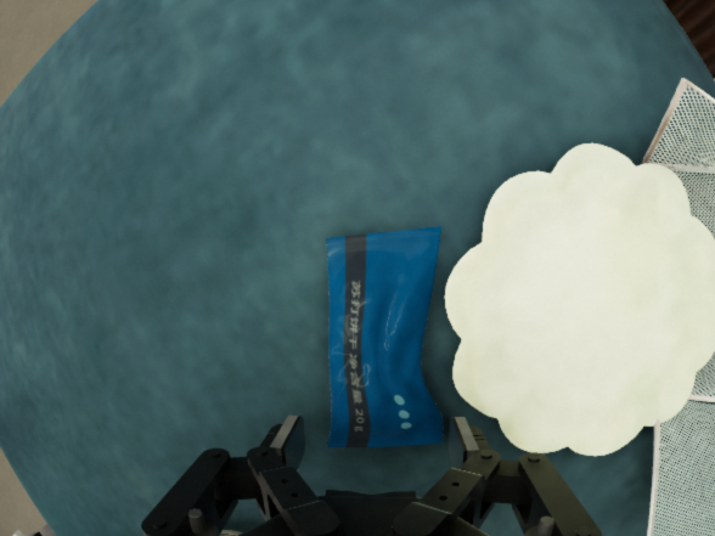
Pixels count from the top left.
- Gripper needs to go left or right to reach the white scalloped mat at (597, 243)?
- Right
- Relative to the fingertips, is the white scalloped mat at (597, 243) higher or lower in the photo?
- Higher
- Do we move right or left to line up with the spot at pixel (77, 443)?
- Left
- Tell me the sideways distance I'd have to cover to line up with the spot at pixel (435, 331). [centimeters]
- 3.0 centimeters right
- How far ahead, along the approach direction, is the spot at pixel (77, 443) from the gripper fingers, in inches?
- 1.2 inches
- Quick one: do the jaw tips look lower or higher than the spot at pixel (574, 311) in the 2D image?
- Lower
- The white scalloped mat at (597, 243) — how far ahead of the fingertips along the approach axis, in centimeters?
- 0.6 centimeters
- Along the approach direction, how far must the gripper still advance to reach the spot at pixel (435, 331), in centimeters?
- 1.4 centimeters
